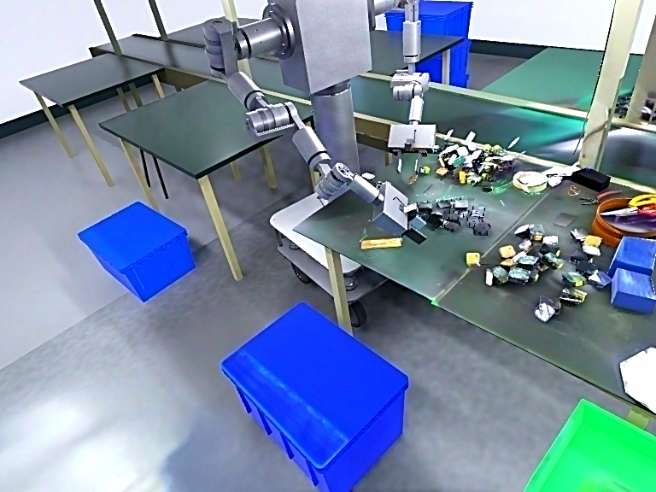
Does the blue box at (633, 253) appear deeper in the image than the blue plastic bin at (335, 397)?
Nope.

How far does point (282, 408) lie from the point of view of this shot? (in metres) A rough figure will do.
About 1.4 metres from the camera.

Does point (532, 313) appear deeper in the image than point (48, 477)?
Nope.

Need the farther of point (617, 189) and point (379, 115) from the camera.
That's point (379, 115).

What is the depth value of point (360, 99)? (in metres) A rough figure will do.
Around 2.4 metres.

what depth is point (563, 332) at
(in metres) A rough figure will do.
1.0 metres from the camera.

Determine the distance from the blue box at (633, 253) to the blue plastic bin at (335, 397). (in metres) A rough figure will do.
I'd say 0.9 metres.

